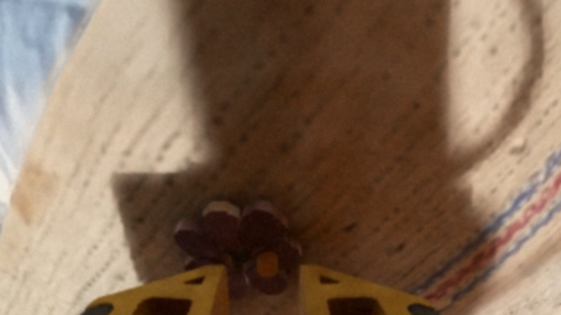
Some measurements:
Need the left-right offset of the dark purple flower seen at (269, 219) wrt the fingertips.
Answer:
Right: 0.2 cm.
Tool tip moves 2 cm along its heading. Still short of the dark purple flower seen at (269, 219) afterwards?
Answer:
No.
Do we move right or left to line up with the point at (406, 283)?
Answer:
Right.
Give the fingertip-relative position of the point at (234, 142), gripper frame.
Answer:
Left: 0.7 cm; up: 3.4 cm; forward: 1.2 cm.
How far should I advance the hand so its fingertips are level with the point at (406, 283)?
Answer:
~1.3 cm.
Homework: given the wrist camera view, must the robot's hand move up or down to point directly at the dark purple flower seen at (269, 219)?
Answer:
Up.
